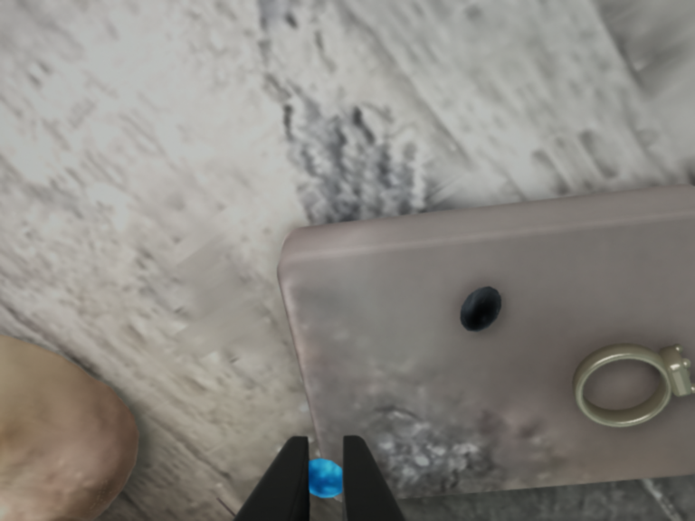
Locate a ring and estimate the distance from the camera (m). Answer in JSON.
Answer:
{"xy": [670, 370], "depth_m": 0.129}

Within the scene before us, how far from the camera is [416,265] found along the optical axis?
5.03 inches

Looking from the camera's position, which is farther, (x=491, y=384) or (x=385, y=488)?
(x=491, y=384)

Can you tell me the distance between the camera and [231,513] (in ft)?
0.548

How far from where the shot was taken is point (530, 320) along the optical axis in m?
0.132

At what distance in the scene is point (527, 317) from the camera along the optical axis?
0.132 meters

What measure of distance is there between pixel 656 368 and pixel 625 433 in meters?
0.016

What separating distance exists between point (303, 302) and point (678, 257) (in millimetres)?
66

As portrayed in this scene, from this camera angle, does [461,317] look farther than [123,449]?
No

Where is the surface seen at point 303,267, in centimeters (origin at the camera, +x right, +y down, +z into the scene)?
(-0.8, 0.1, 12.8)

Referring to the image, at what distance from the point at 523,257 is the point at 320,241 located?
36mm

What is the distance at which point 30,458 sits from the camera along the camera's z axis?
5.57 inches

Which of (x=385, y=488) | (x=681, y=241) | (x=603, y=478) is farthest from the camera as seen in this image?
(x=603, y=478)

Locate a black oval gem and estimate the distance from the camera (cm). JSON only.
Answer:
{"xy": [471, 313], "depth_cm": 12.8}

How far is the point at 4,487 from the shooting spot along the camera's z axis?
0.472 ft

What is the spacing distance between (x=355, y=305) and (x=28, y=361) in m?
0.068

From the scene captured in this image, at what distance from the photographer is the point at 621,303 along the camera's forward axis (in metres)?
0.130

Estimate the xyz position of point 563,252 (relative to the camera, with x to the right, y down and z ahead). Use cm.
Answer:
(3.7, -0.1, 12.6)

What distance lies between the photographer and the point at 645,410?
0.450 ft
